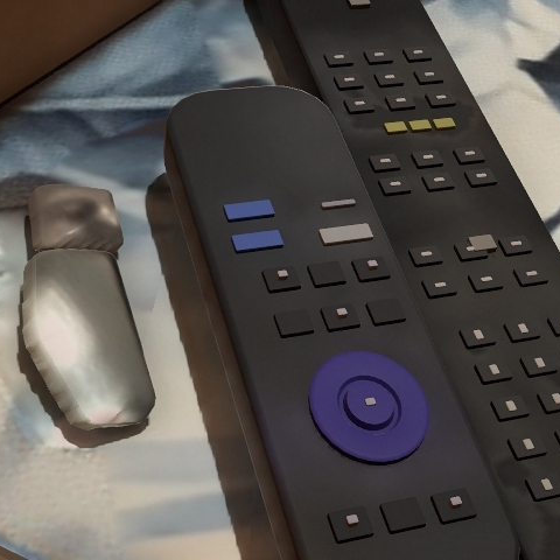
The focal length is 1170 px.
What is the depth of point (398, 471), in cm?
22.0
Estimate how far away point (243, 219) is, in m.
0.256
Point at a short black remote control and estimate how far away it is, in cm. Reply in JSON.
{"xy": [378, 469], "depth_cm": 21.9}
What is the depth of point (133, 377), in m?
0.241
